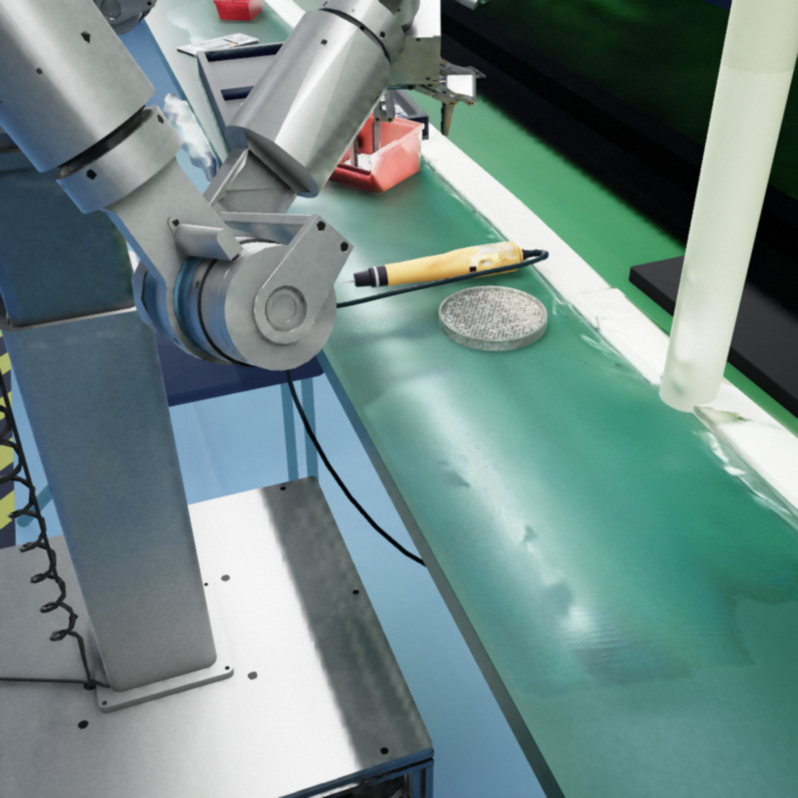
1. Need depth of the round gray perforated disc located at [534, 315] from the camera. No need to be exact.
42 in.
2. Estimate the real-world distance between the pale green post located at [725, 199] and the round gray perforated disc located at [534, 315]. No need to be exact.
It comes to 12 in.
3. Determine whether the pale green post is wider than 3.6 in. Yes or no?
no
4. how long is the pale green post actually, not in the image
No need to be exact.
Estimated 13 in.
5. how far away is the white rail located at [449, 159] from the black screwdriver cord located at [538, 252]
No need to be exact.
My estimate is 15 in.
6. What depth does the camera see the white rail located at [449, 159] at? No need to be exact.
57 in or so.
